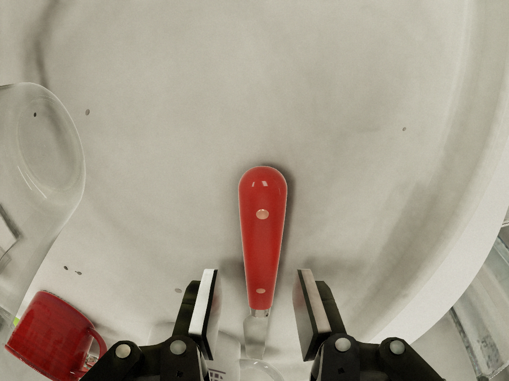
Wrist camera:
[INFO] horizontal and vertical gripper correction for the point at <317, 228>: 2.7 cm right / 2.6 cm up
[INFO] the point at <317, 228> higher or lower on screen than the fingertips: higher
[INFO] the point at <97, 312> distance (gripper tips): 16.7 cm
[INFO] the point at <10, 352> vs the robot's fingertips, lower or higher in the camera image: lower
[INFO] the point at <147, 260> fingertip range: 6.0 cm
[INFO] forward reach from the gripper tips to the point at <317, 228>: 0.6 cm
